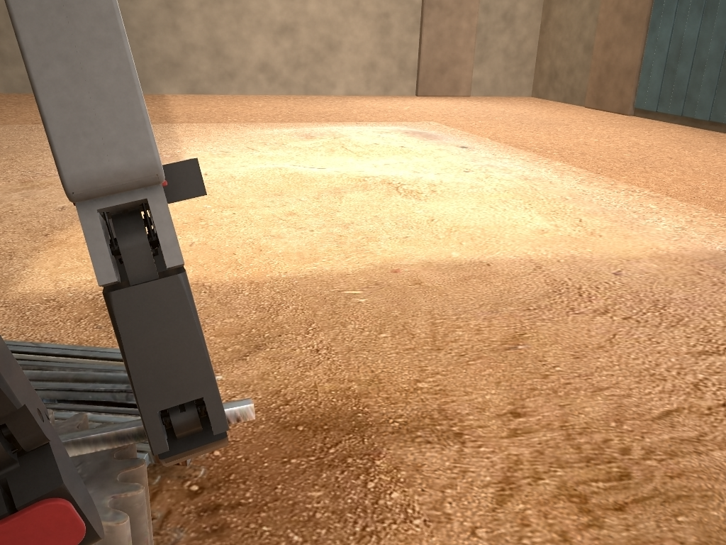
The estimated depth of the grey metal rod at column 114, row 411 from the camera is 0.574 meters.
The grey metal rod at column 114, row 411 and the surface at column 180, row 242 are 0.548 meters apart.
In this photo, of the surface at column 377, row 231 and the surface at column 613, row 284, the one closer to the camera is the surface at column 613, row 284.
